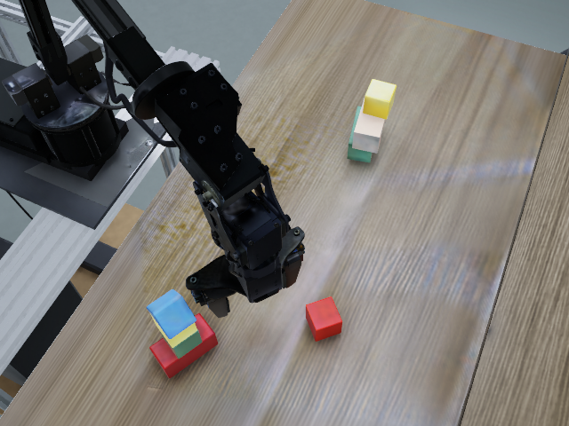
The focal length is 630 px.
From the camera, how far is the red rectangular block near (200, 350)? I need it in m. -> I'd estimate 0.634 m.
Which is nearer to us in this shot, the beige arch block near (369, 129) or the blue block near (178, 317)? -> That's the blue block.
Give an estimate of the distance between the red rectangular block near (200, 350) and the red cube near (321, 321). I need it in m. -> Close to 0.125 m.
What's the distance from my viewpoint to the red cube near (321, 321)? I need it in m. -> Maybe 0.633 m.
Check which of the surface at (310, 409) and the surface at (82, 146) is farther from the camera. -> Farther: the surface at (82, 146)
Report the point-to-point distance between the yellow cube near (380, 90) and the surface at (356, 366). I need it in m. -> Best guess: 0.304 m.
